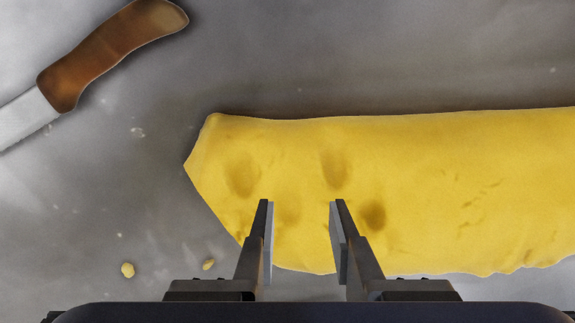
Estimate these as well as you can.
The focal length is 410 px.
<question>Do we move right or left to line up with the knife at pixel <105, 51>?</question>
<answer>left</answer>
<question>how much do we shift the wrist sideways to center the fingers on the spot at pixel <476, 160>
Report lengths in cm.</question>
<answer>right by 12.9</answer>
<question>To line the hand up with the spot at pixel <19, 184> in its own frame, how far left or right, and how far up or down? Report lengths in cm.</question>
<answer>left by 25.3, then down by 4.5</answer>
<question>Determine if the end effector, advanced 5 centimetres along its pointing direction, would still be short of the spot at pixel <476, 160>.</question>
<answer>yes</answer>
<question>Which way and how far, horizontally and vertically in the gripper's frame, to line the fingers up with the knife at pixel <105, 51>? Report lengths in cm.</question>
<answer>left by 14.6, then up by 7.4</answer>
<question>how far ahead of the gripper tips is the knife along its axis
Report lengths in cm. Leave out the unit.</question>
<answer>12.9</answer>
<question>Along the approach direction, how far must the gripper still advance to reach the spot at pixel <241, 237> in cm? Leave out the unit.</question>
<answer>8.9</answer>
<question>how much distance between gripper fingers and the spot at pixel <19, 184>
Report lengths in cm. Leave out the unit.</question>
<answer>29.9</answer>
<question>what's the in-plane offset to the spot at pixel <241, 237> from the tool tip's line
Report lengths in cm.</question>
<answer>left by 4.3, then down by 6.3</answer>
